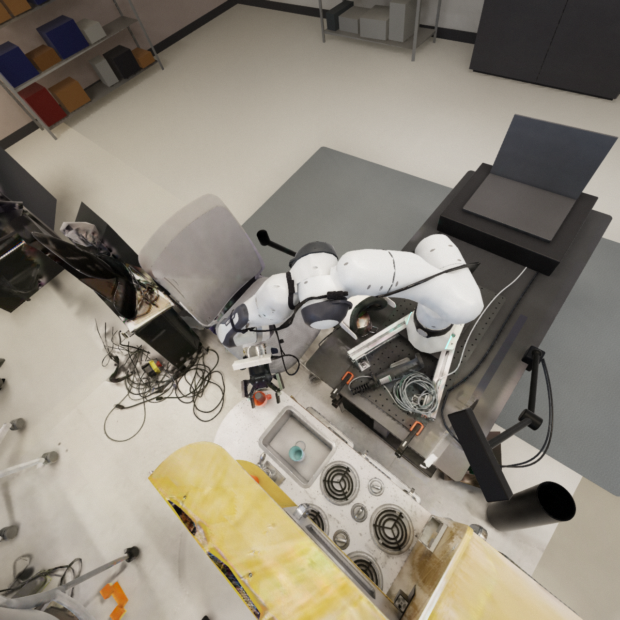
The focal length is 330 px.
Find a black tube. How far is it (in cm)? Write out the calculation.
Pixel: (508, 516)
Endpoints: (527, 488), (534, 526)
Size in pixels = √((534 − 527)² + (526 − 488)²) = 39 px
True size ≈ 14.4 cm
Depth = focal length × true size / size in pixels = 330 × 14.4 / 39 = 121.8 cm
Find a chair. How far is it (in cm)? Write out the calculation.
Pixel: (197, 248)
Endpoints: (174, 298), (242, 227)
Size in pixels = √((242 − 174)² + (298 − 227)²) = 98 px
True size ≈ 43.3 cm
Depth = focal length × true size / size in pixels = 330 × 43.3 / 98 = 145.8 cm
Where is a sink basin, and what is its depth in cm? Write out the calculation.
Pixel: (300, 428)
Endpoints: (270, 424), (323, 469)
Size in pixels = √((323 − 270)² + (469 − 424)²) = 70 px
True size ≈ 25.4 cm
Depth = focal length × true size / size in pixels = 330 × 25.4 / 70 = 119.7 cm
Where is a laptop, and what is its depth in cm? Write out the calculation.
Pixel: (544, 151)
Endpoints: (498, 150), (579, 195)
Size in pixels = √((579 − 498)² + (195 − 150)²) = 93 px
True size ≈ 33.7 cm
Depth = focal length × true size / size in pixels = 330 × 33.7 / 93 = 119.6 cm
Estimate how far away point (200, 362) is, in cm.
206.9
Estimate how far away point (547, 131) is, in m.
1.185
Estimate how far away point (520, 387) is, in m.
1.690
